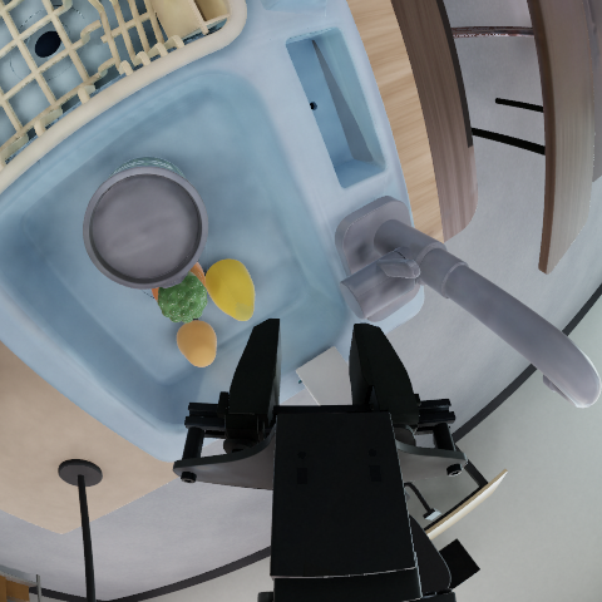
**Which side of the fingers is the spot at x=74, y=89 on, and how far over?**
left 0.134 m

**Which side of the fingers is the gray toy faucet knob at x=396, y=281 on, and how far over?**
right 0.044 m

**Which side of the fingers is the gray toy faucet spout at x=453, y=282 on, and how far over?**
right 0.069 m

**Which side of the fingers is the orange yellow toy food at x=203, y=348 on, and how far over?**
left 0.076 m

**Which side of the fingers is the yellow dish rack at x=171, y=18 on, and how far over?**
left 0.071 m

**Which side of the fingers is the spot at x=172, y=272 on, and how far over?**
left 0.075 m

